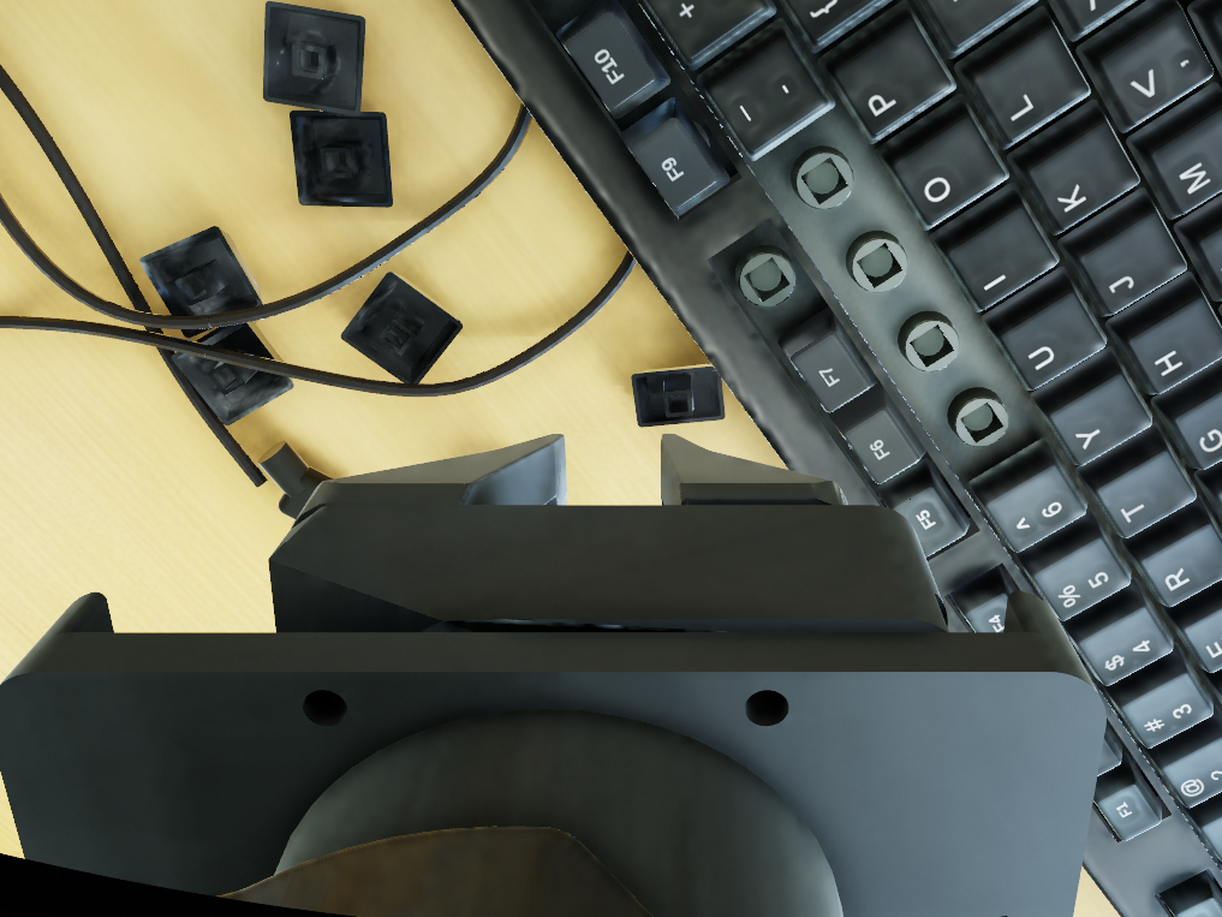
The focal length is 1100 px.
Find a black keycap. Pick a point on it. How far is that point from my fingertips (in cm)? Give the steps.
Where the fingertips would meet: at (614, 467), depth ≈ 20.4 cm
Black keycap: at (659, 387), depth ≈ 22.7 cm
Ahead = object depth - fingertip depth = 22.7 - 20.4 = 2.3 cm
Right of the fingertips ≈ 0.8 cm
Down from the fingertips ≈ -1.4 cm
Total distance = √(ahead² + right² + down²) = √(2.3² + 0.8² + (-1.4)²) = 2.8 cm
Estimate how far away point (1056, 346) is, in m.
0.201
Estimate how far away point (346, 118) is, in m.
0.207
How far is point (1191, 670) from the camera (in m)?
0.228
